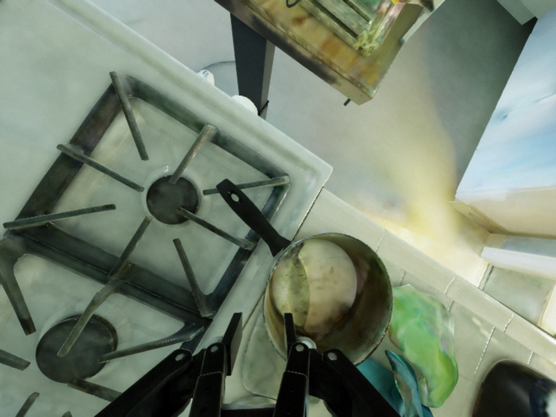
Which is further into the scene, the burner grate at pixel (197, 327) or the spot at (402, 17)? spot at (402, 17)
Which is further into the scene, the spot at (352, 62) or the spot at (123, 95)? spot at (352, 62)
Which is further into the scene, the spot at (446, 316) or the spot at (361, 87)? spot at (361, 87)
